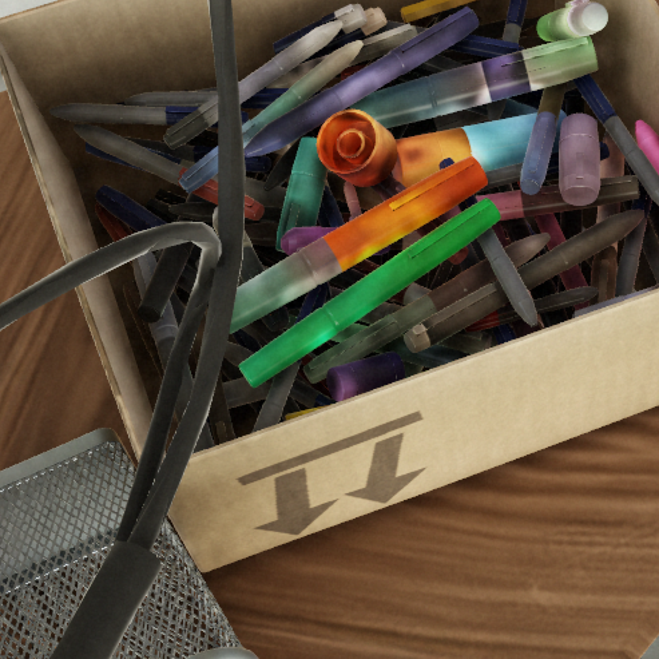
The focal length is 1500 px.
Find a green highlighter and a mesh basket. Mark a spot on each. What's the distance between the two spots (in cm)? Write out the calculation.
Green highlighter: at (281, 349), depth ≈ 53.3 cm
Mesh basket: at (79, 509), depth ≈ 50.0 cm
Difference across the image ≈ 8.1 cm
Depth difference = 53.3 - 50.0 = 3.3 cm
Straight-line distance = √(difference across the image² + depth difference²) = √(8.1² + 3.3²) = 8.7 cm
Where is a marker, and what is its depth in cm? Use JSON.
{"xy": [440, 90], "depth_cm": 60.0}
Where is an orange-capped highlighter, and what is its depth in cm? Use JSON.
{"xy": [439, 187], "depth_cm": 55.7}
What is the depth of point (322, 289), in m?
0.557
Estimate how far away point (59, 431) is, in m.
0.597
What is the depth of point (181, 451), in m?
0.311
